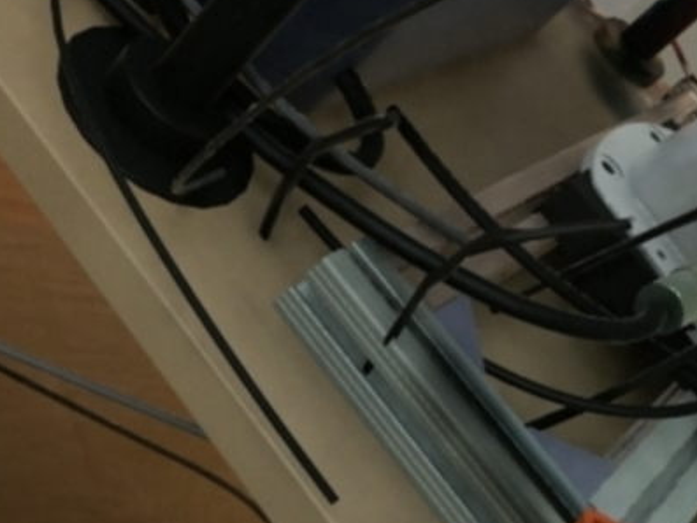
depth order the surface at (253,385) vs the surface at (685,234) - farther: the surface at (685,234)
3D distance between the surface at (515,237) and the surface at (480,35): 32.5cm
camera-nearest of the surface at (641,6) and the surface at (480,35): the surface at (480,35)
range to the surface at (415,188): 69.6cm
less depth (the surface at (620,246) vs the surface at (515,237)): the surface at (515,237)
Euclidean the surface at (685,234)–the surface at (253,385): 27.3cm
